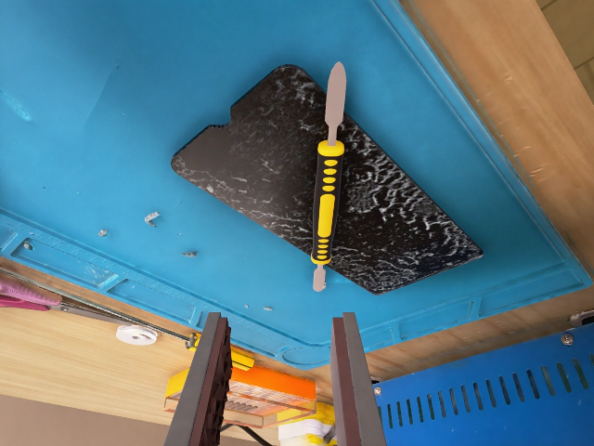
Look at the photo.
### How far is the yellow-black handled scraper near (335, 153) from where the picture was taken? In millimetres, please. Number only.
158

### how far away is the yellow handled screwdriver near (189, 343) from the camera in this shot
In millimetres, please. Number only.
321

### Looking from the camera, how much further away is pixel (269, 308) than pixel (342, 415)? In millimetres, please. Number only.
193

### Looking at this photo, what's the depth of pixel (399, 111)? In millimetres, please. Number only.
158

### Is pixel (391, 51) out past 300 mm from the camera?
No.

